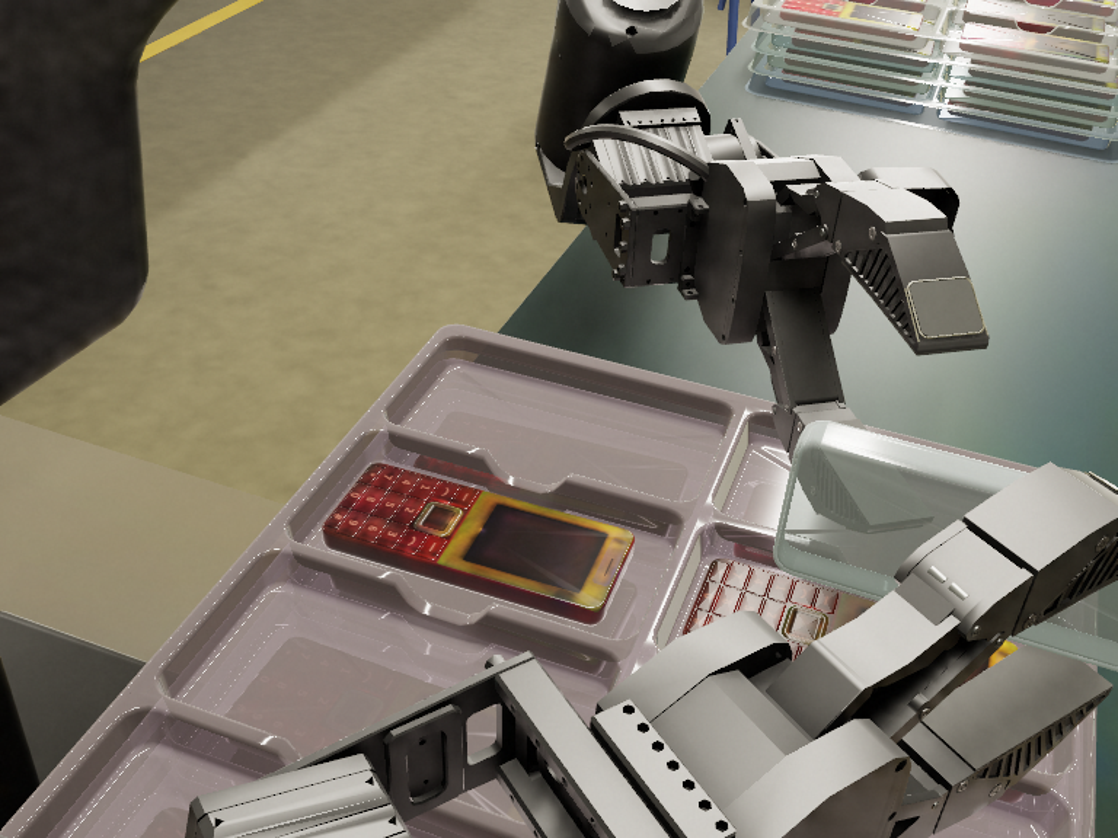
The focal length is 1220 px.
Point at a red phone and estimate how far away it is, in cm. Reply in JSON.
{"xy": [497, 565], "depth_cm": 53.1}
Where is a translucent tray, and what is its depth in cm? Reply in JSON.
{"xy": [757, 66], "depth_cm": 119.0}
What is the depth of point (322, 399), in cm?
204.2
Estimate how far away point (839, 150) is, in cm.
110.3
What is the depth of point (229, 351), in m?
2.141
